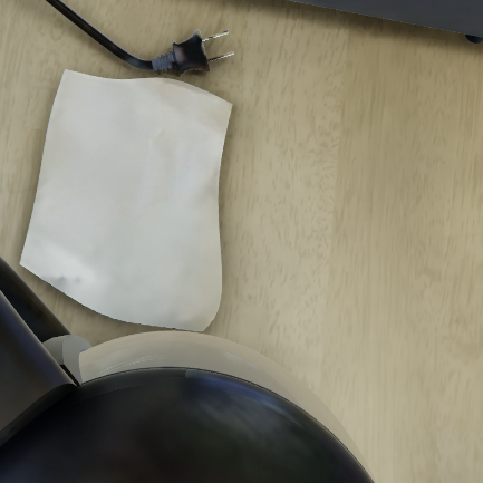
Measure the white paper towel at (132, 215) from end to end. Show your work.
Physical size ~ 14.6 cm
Edges: (112, 317), (160, 78)
Apparent size = sqrt((160 - 112)**2 + (317 - 78)**2) = 244 px
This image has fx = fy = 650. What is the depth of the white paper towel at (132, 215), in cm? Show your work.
Depth = focal length * physical size / apparent size = 650 * 14.6 / 244 = 38.9 cm
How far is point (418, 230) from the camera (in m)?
0.374
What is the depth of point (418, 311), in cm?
36.2
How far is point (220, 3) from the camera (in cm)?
41.6
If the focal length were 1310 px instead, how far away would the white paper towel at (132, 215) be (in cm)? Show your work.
Depth = focal length * physical size / apparent size = 1310 * 14.6 / 244 = 78.4 cm
